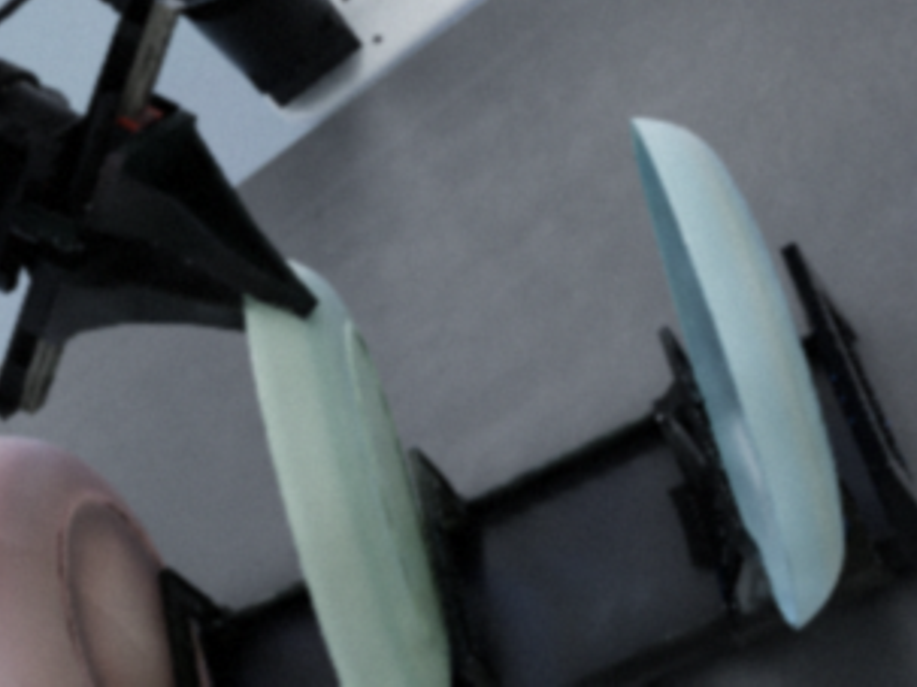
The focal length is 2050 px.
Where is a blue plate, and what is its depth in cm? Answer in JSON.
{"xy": [685, 192], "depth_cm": 69.4}
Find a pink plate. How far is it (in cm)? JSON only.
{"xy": [83, 621], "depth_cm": 75.1}
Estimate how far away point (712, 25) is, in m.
0.990
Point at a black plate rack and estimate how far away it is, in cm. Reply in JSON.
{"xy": [618, 579], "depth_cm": 84.4}
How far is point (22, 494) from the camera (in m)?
0.755
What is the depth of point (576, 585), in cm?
85.0
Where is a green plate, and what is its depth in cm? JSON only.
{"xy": [298, 376], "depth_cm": 67.7}
